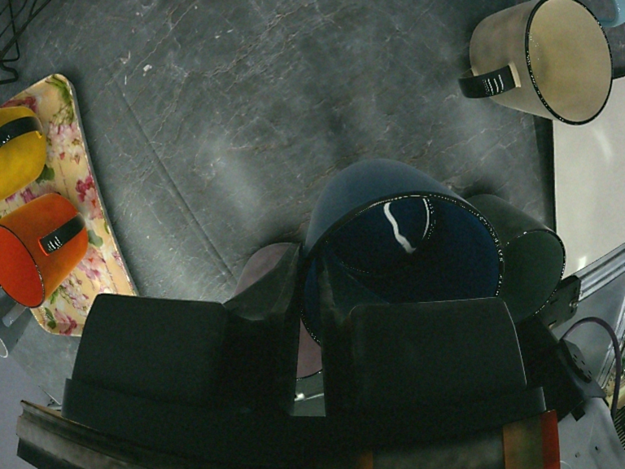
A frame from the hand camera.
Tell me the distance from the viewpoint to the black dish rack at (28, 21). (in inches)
4.9 inches
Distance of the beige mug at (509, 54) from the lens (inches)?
5.8 inches
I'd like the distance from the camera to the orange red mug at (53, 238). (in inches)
7.3 inches
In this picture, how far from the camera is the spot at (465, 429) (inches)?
1.0 inches
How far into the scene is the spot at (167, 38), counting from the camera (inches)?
7.8 inches
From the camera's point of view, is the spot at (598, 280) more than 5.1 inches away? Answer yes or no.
Yes
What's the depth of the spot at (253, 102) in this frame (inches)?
8.9 inches
